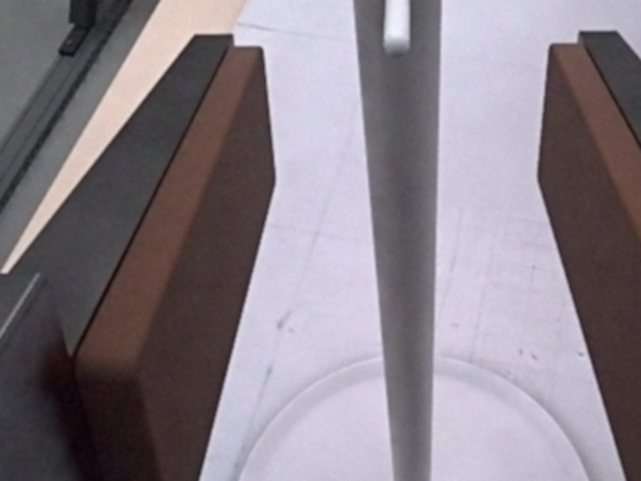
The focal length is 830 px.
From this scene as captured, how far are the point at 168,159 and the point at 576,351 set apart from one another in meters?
0.505

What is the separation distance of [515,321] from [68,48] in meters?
1.296

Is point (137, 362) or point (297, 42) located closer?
point (137, 362)

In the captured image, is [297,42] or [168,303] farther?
[297,42]

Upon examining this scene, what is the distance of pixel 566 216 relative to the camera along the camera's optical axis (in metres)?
0.070

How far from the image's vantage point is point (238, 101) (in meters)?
0.069

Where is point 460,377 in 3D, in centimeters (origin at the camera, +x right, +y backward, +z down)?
(8.7, -51.3, 8.5)

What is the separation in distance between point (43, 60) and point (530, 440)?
1.418 m

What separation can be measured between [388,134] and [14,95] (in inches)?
60.94

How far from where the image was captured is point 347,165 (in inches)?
24.86

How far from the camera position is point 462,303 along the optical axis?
55.4 centimetres

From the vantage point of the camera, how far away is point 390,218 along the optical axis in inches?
8.65

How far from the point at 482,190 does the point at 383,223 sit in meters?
0.398

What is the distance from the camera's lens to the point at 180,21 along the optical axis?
77.1 centimetres

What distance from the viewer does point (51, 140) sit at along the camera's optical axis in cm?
153.6

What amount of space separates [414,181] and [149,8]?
162.6 centimetres

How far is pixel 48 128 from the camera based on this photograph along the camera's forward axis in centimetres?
153.9

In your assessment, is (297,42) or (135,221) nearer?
(135,221)

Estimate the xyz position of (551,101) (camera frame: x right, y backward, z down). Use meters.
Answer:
(0.022, -0.077, -0.013)

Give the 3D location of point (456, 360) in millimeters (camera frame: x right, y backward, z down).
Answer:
(85, -518, 75)

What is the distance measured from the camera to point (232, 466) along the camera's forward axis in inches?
19.90
